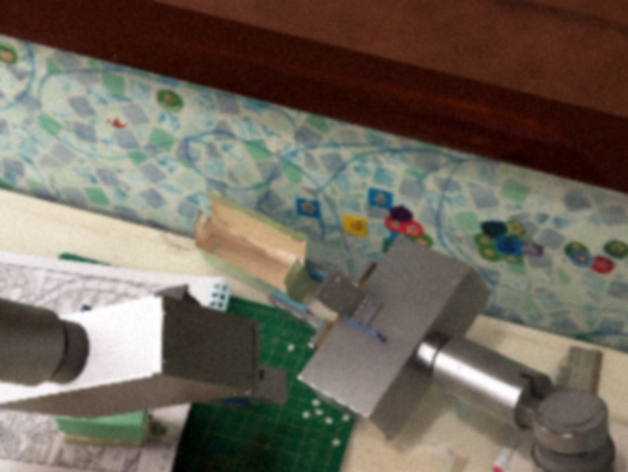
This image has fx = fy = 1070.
- Is the camera closer to the green cardboard box at [266, 246] than to the point at [489, 25]?
A) Yes
B) No
- B
- What's the length of the vector from the point at [489, 25] to the green cardboard box at [266, 246]?
A) 11.7 inches
B) 5.6 inches
- A
- Which sits further from the lens, the point at [8, 430] or the point at [493, 376]?
A) the point at [493, 376]
B) the point at [8, 430]
- B
- What distance is the point at [253, 326] from the camera at?
A) 25.3 inches
B) 54.4 inches
- A
- What is the distance between the camera and the point at [443, 439]?
A) 34.7 inches
B) 148.8 inches
C) 71.9 inches
- A
- 20 inches: is the point at [281, 45] farther than that from the camera?
A) No
B) Yes
- B
- I want to know how far the point at [376, 307] is from the camera.
A) 33.4 inches
B) 60.2 inches
C) 18.5 inches
- A
- How far do you reckon the point at [8, 430] is from the point at [281, 45]?
A) 8.9 inches
B) 14.7 inches
- B
